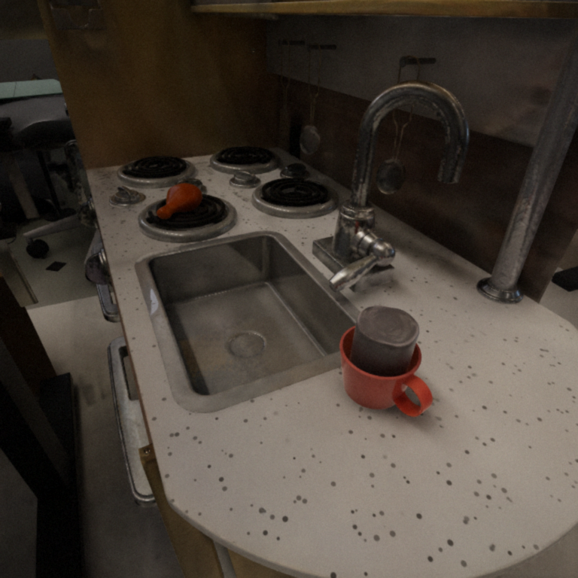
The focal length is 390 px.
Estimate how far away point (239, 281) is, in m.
0.524
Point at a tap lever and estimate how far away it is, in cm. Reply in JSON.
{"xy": [378, 253], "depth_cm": 38.5}
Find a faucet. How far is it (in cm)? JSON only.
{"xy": [369, 126], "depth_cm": 35.5}
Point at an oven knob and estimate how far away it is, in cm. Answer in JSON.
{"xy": [92, 268], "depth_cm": 52.5}
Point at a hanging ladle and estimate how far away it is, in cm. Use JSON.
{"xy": [309, 138], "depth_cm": 61.4}
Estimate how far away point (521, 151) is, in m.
0.379
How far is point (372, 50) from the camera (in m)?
0.489
